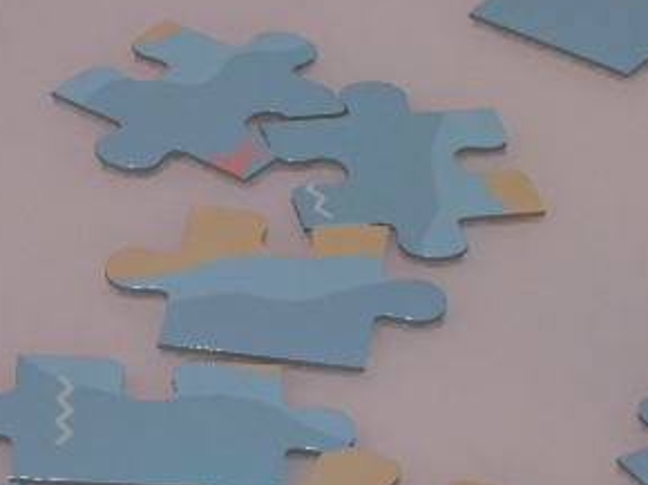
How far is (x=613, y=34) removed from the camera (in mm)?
540

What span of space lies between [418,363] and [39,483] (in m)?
0.05

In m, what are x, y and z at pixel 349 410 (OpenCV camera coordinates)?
(0.003, 0.018, 0.474)

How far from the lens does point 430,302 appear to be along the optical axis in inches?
19.25

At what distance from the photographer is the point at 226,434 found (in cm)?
46.6

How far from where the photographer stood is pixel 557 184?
51.4cm

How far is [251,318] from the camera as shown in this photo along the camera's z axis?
484mm

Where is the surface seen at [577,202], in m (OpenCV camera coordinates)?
(0.029, -0.005, 0.511)

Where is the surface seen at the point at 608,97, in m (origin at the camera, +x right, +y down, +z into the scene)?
(0.033, -0.017, 0.531)

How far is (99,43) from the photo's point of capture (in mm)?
533

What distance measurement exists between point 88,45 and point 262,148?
0.102ft

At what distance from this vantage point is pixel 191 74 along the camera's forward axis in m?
0.53

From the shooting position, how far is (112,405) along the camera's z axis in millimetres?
469

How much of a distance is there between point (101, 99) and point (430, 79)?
0.131 feet

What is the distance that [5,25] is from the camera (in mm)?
535
